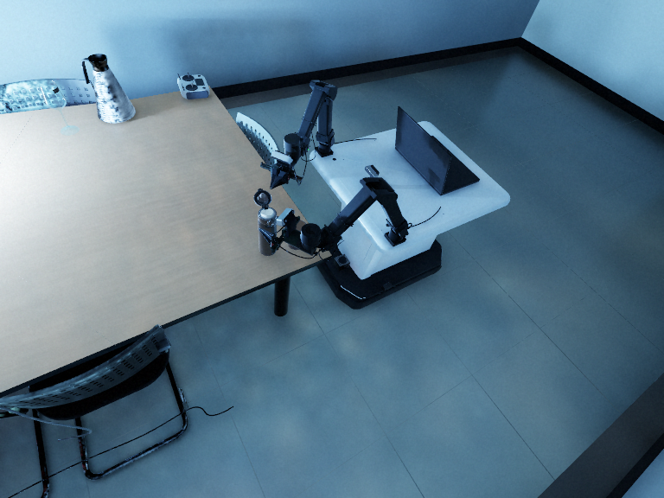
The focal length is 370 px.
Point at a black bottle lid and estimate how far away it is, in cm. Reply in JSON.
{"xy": [269, 213], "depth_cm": 127.3}
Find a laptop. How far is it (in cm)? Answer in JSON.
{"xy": [440, 158], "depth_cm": 161.6}
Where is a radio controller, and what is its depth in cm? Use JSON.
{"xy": [194, 85], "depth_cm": 198.3}
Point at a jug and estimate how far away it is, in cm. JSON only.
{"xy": [107, 93], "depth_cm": 169.1}
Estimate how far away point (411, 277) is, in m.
2.236
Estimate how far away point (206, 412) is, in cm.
173.8
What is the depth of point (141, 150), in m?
1.687
